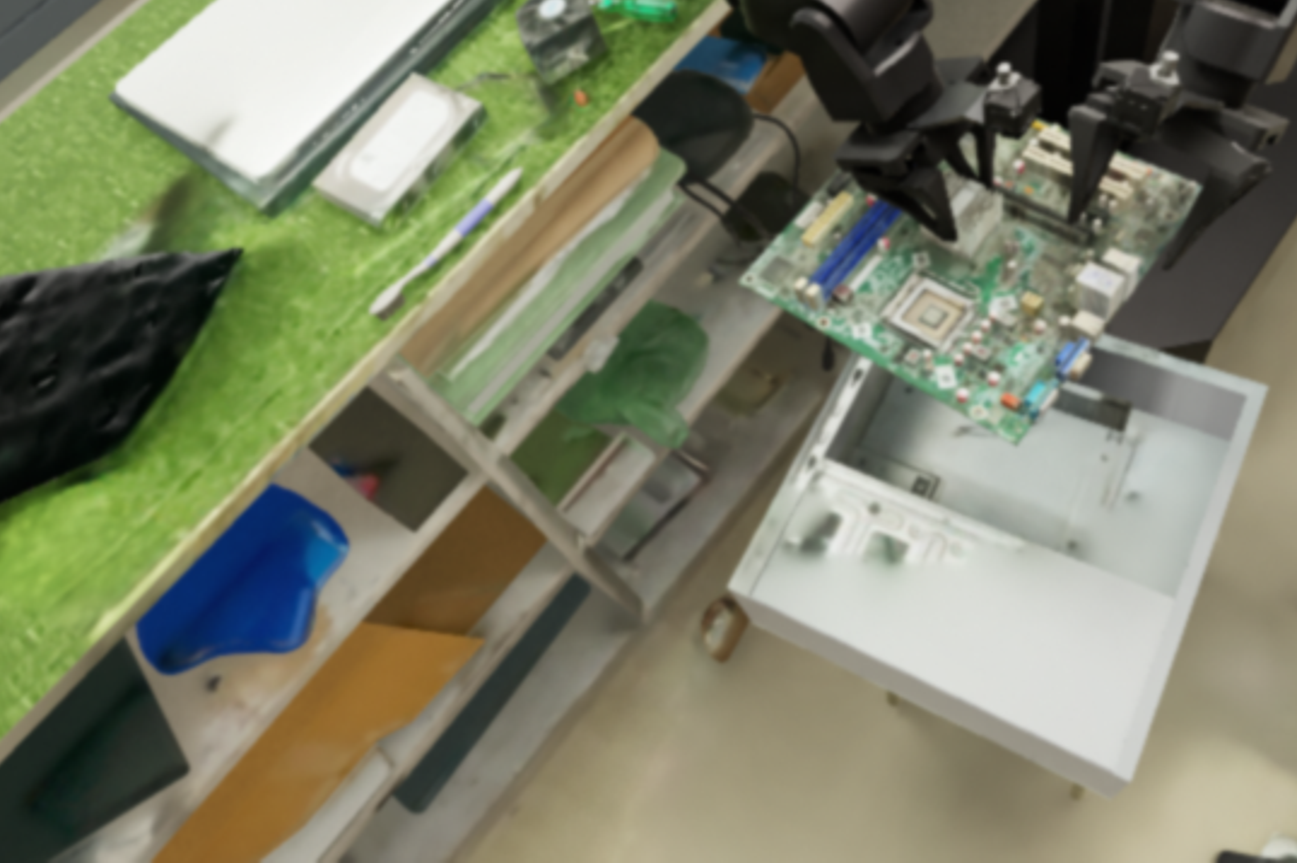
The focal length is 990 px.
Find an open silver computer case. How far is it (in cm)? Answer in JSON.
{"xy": [873, 517], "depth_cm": 86.7}
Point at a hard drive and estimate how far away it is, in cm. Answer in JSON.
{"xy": [394, 189], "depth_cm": 84.2}
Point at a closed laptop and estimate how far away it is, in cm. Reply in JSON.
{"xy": [266, 80], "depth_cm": 91.8}
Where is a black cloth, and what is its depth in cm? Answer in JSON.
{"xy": [68, 341], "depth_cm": 83.1}
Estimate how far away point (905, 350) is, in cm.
69.3
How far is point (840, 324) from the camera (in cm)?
71.5
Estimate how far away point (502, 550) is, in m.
1.226
